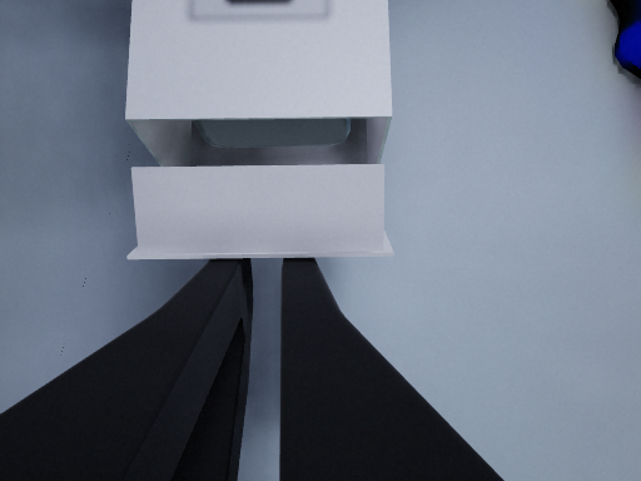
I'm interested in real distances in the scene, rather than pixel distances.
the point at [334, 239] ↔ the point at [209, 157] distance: 5.6 centimetres.
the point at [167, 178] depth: 9.6 centimetres.
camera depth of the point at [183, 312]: 8.0 centimetres.
